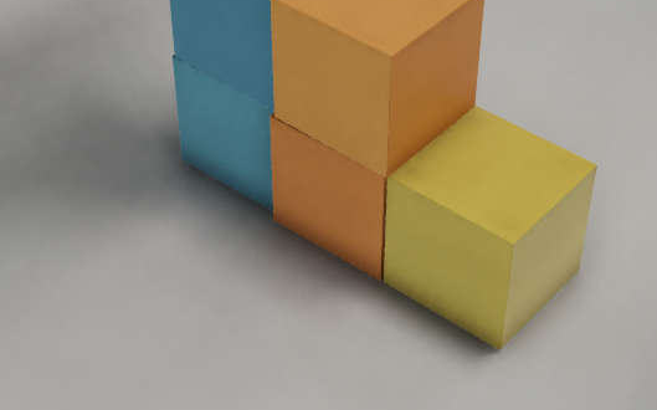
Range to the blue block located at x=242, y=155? The blue block located at x=242, y=155 lies at roughly 0.41 m from the camera.
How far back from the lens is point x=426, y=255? In camera coordinates, point x=426, y=255 has a depth of 0.37 m.
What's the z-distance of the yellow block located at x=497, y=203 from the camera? In this image, the depth of the yellow block located at x=497, y=203 is roughly 0.36 m.
